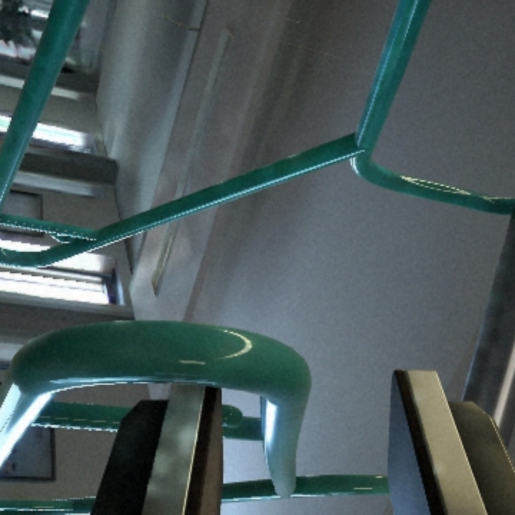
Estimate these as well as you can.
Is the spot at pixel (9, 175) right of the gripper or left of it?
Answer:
Left
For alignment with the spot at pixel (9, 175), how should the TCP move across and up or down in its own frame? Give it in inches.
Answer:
Left by 4.5 in and down by 1.2 in
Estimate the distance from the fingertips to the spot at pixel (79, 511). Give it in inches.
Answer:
13.3 in
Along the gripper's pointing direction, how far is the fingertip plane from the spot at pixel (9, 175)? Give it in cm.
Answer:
20.4 cm
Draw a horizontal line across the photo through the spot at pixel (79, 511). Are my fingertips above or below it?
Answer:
Above
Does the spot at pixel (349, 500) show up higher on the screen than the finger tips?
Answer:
No
